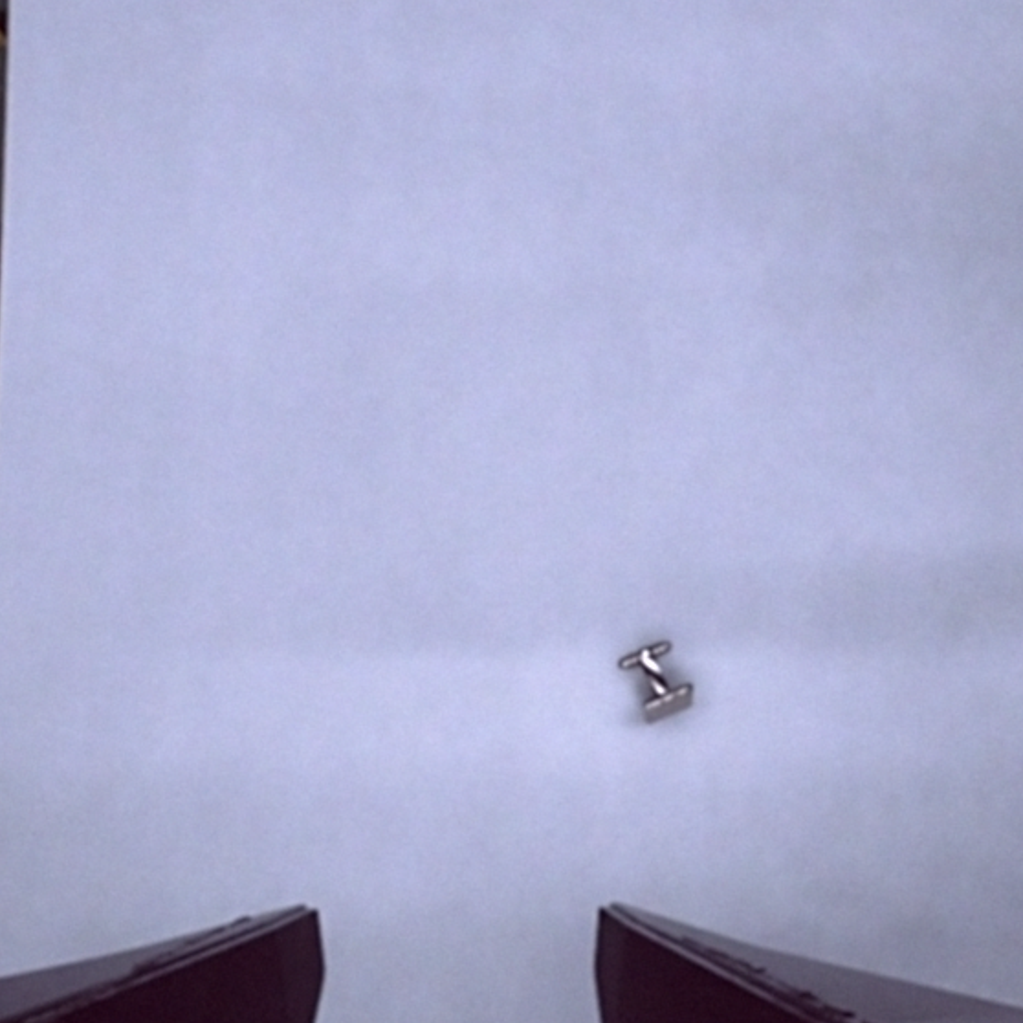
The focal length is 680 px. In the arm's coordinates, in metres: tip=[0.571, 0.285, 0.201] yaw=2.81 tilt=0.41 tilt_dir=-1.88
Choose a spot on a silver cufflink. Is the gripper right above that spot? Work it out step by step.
Silver cufflink: at (668, 704)
Spot straight below the gripper: (481, 722)
Error right in the picture: about 0.055 m
Error up in the picture: about 0.006 m
Picture right, in the arm's axes = (cos(yaw), sin(yaw)) = (cos(2.81), sin(2.81)) = (-0.946, 0.326)
Picture up, in the arm's axes = (-sin(yaw), cos(yaw)) = (-0.326, -0.946)
Move = error right * picture right + error up * picture up = 0.055 * (-0.946, 0.326) + 0.006 * (-0.326, -0.946) = (-0.054, 0.012) m
Goal = tip + move = (0.571, 0.285) + (-0.054, 0.012) = (0.517, 0.297) m
Distance to move = sqrt((-0.054)^2 + 0.012^2) = 0.055 m
Lined up (within 0.02 m)? 0.055 >= 0.02, so no
